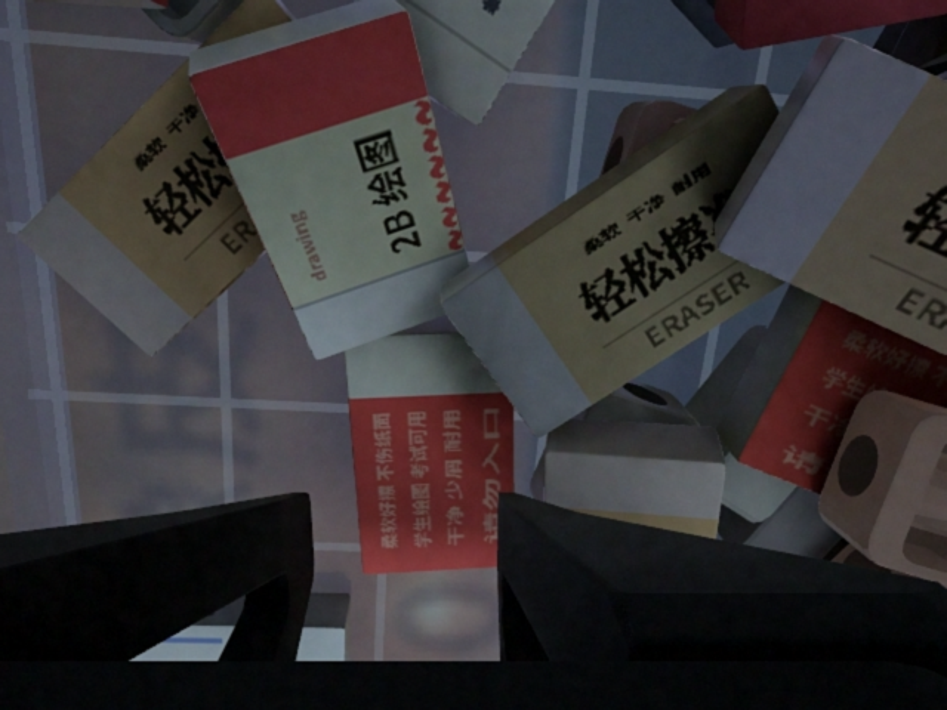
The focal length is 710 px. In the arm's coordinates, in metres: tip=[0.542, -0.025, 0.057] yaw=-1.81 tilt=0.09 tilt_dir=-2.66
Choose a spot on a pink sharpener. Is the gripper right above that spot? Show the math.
Pink sharpener: at (638, 116)
Going straight down, the gripper lands at: (407, 500)
Gap right in the picture ≈ 0.036 m
Gap up in the picture ≈ 0.061 m
Picture right, in the arm's axes = (cos(yaw), sin(yaw)) = (cos(-1.81), sin(-1.81)) = (-0.237, -0.972)
Picture up, in the arm's axes = (-sin(yaw), cos(yaw)) = (0.972, -0.237)
Move = gap right · picture right + gap up · picture up = 0.036 · (-0.237, -0.972) + 0.061 · (0.972, -0.237) = (0.051, -0.049) m
Goal = tip + move = (0.542, -0.025) + (0.051, -0.049) = (0.593, -0.074) m
Length of the move = √(0.051² + (-0.049)²) = 0.071 m
Lined up (within 0.02 m)? 0.071 ≥ 0.02, so no
